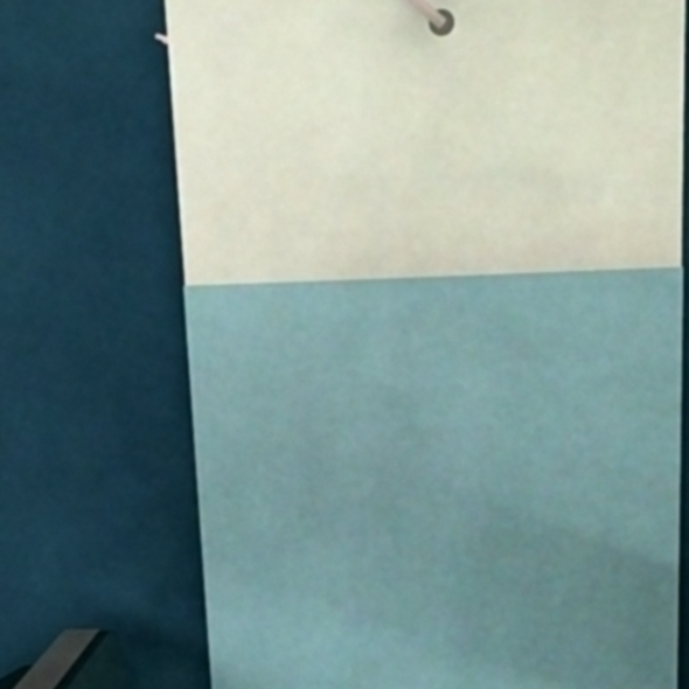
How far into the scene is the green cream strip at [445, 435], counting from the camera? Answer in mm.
146 mm.
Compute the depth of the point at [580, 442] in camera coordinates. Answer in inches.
5.7 in.
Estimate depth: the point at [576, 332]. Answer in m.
0.144 m.
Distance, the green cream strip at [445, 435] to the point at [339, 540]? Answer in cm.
2.2 cm.
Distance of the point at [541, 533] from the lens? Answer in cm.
14.7 cm.
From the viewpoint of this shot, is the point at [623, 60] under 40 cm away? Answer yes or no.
Yes.
